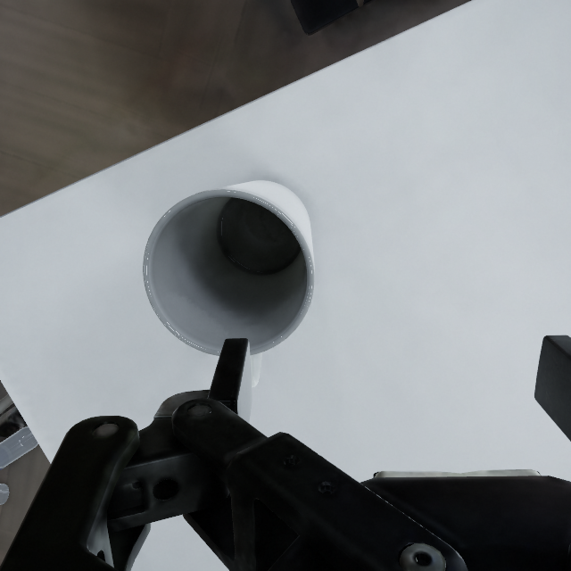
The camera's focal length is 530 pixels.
1. I need to know: is point x=414, y=484 nearer the camera than the white cup @ x=227, y=233 is? Format: JSON
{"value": true}
2. I need to know: is point x=466, y=263 nearer the camera than point x=141, y=509 is? Format: JSON
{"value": false}
3. What is the true 3D distance from point x=133, y=135 to the white cup @ x=227, y=233, in inches? Format: JSON
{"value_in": 32.3}
4. the depth at point x=73, y=98, in inches? Format: JSON
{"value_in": 42.5}
5. In this picture, how far from the camera is point x=133, y=135, in inches? Format: JSON
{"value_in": 42.9}
6. Looking at this photo, what's the depth of point x=173, y=37, in inches? Format: JSON
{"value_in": 40.5}
7. Camera distance of point x=20, y=81, in inches? Format: JSON
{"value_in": 42.5}
